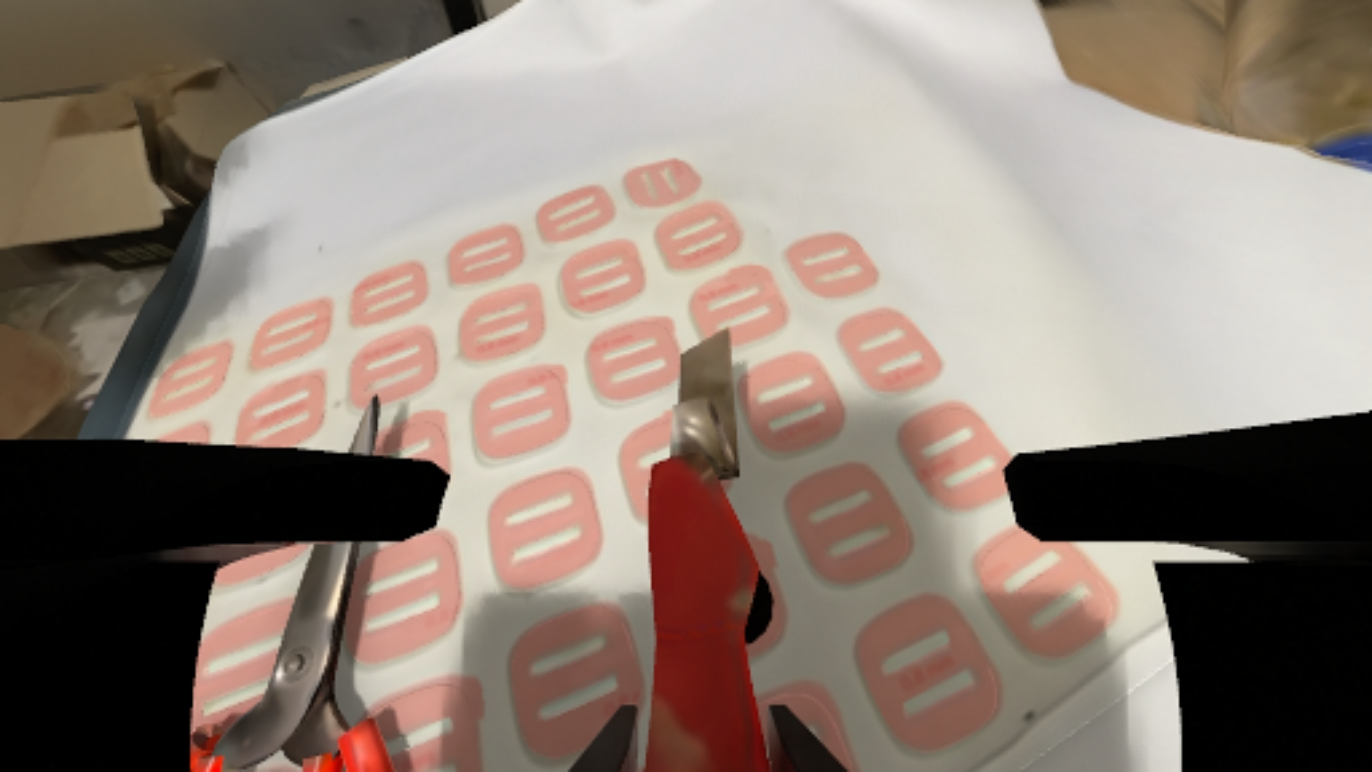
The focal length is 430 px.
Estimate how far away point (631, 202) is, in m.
0.244
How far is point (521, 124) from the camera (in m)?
0.291
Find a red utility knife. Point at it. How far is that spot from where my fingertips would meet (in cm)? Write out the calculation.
Where the fingertips would meet: pixel (694, 726), depth ≈ 9.8 cm
Red utility knife: pixel (719, 588), depth ≈ 9.6 cm
Forward = object depth − fingertip depth = 9.6 − 9.8 = -0.2 cm
Right of the fingertips ≈ 0.6 cm
Down from the fingertips ≈ -3.3 cm
Total distance = √(forward² + right² + down²) = √((-0.2)² + 0.6² + (-3.3)²) = 3.4 cm
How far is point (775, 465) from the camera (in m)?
0.171
